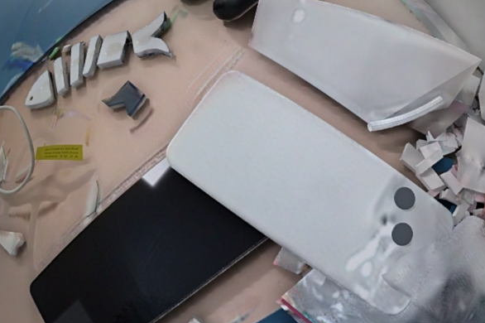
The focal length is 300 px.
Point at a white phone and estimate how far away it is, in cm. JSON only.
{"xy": [259, 166], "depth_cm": 14.0}
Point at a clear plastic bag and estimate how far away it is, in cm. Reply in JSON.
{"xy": [445, 310], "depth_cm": 13.0}
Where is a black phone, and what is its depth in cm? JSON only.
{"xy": [79, 306], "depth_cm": 14.2}
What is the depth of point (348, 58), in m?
0.146
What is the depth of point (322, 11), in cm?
13.8
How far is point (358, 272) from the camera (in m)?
0.134
